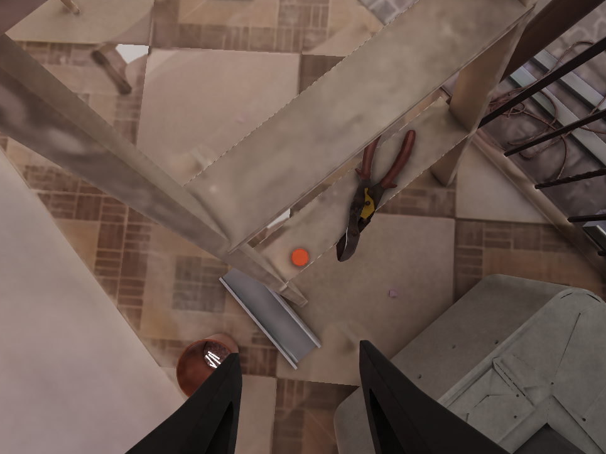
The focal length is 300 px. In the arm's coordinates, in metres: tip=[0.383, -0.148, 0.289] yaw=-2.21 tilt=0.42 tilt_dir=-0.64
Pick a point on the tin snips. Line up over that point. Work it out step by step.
Tin snips: at (367, 198)
Spot straight below the gripper: (301, 265)
Error right in the picture: about 0.114 m
Error up in the picture: about 0.103 m
Picture right, in the arm's axes = (cos(yaw), sin(yaw)) = (cos(-2.21), sin(-2.21)) = (-0.597, -0.803)
Picture up, in the arm's axes = (-sin(yaw), cos(yaw)) = (0.803, -0.597)
Move = error right * picture right + error up * picture up = 0.114 * (-0.597, -0.803) + 0.103 * (0.803, -0.597) = (0.015, -0.153) m
Target = tip + move = (0.383, -0.148) + (0.015, -0.153) = (0.398, -0.301) m
Length of the move = sqrt(0.015^2 + (-0.153)^2) = 0.154 m
Lined up before moving (within 0.02 m)? 0.154 >= 0.02, so no
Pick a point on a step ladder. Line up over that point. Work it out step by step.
Step ladder: at (424, 44)
Spot straight below the gripper: (301, 265)
Error right in the picture: about 0.139 m
Error up in the picture: about 0.233 m
Picture right, in the arm's axes = (cos(yaw), sin(yaw)) = (cos(-2.21), sin(-2.21)) = (-0.597, -0.803)
Picture up, in the arm's axes = (-sin(yaw), cos(yaw)) = (0.803, -0.597)
Move = error right * picture right + error up * picture up = 0.139 * (-0.597, -0.803) + 0.233 * (0.803, -0.597) = (0.104, -0.251) m
Target = tip + move = (0.383, -0.148) + (0.104, -0.251) = (0.487, -0.399) m
Length of the move = sqrt(0.104^2 + (-0.251)^2) = 0.272 m
Lined up before moving (within 0.02 m)? 0.272 >= 0.02, so no
